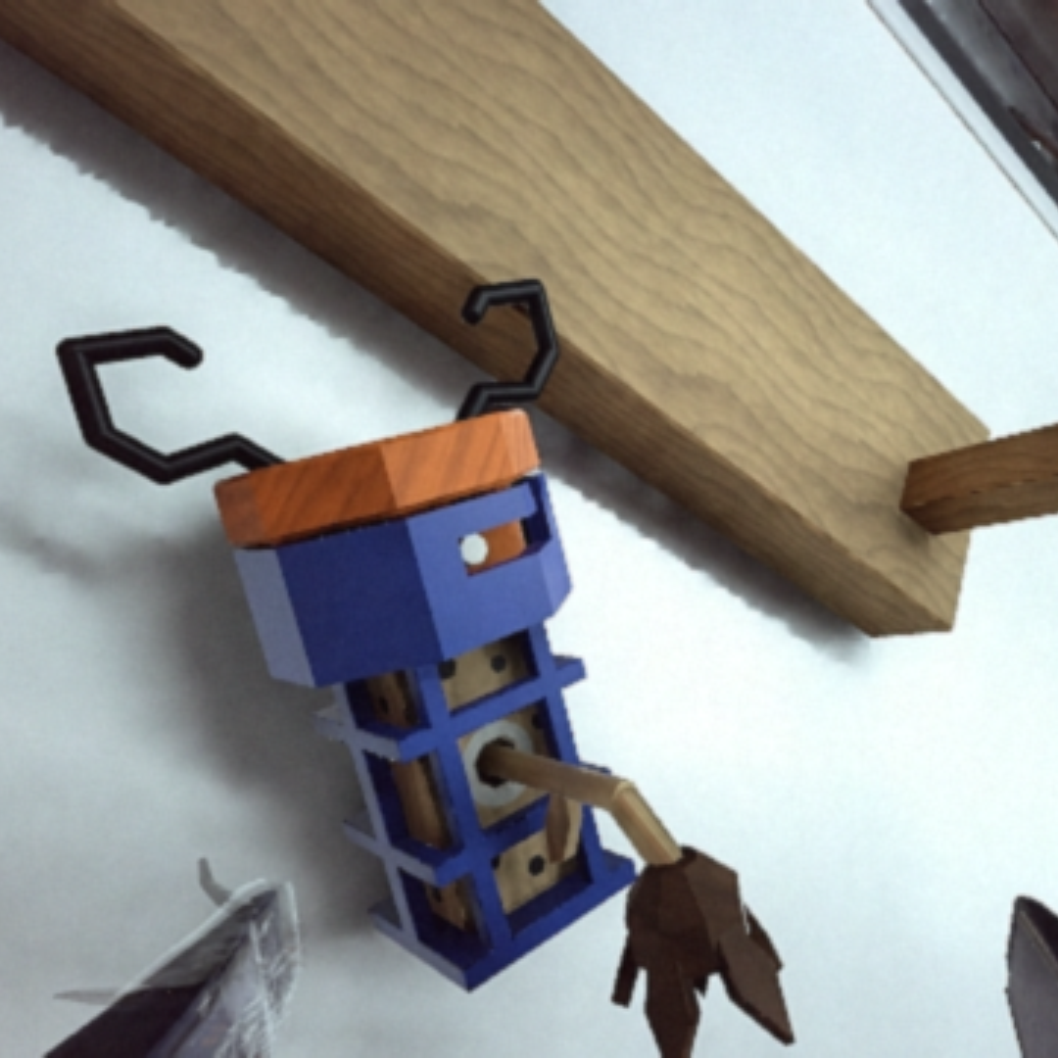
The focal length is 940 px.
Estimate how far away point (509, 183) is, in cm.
19.6
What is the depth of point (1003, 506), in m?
0.24
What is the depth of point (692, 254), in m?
0.23
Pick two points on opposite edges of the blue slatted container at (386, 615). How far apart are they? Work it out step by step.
Real size ≈ 7.9 cm
Opposite edges: (390, 521), (505, 966)
Apparent size = √((505 - 390)² + (966 - 521)²) = 460 px
